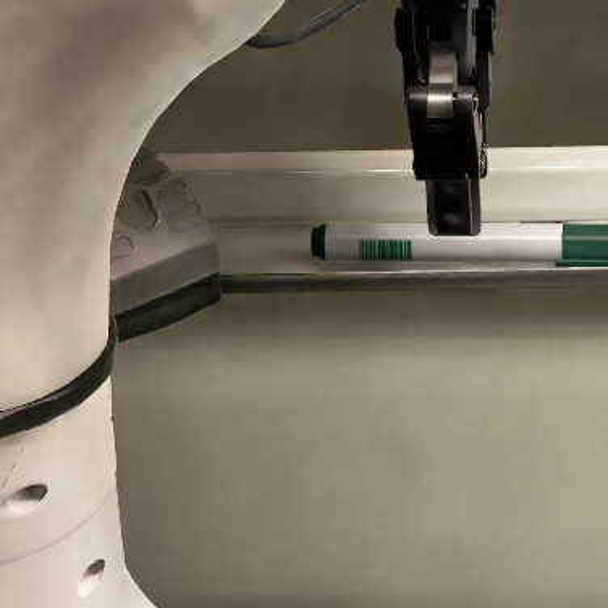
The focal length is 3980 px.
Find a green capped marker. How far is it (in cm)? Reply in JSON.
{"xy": [519, 243], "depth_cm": 174.2}
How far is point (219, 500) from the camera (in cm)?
218.6
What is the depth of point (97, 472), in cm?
110.7
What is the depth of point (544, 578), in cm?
221.1
